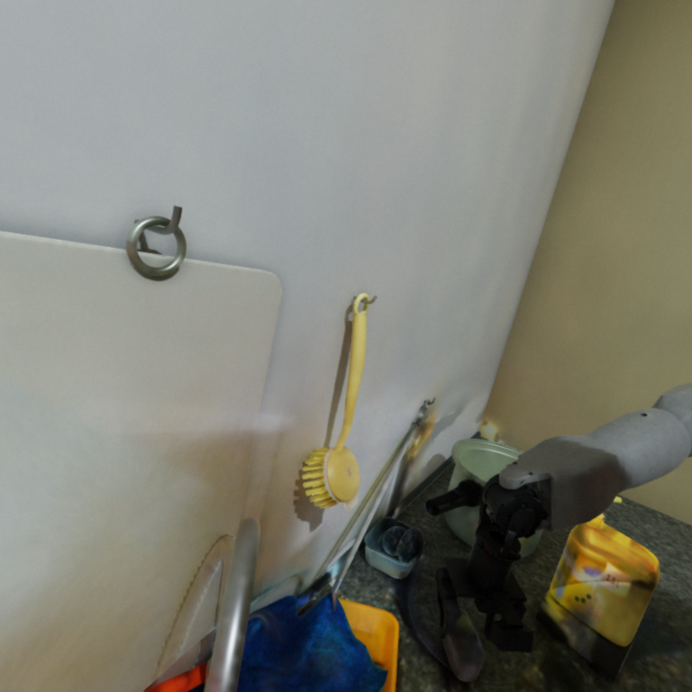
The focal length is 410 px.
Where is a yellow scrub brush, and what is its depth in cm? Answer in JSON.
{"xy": [342, 466], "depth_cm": 48.8}
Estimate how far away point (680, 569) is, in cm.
98.5
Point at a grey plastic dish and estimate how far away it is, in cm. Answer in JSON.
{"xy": [385, 559], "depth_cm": 70.3}
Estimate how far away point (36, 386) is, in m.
0.205
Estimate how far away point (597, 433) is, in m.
0.621
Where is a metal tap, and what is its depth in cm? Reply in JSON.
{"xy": [237, 619], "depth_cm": 24.2}
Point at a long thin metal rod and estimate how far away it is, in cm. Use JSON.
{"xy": [333, 598], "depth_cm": 54.7}
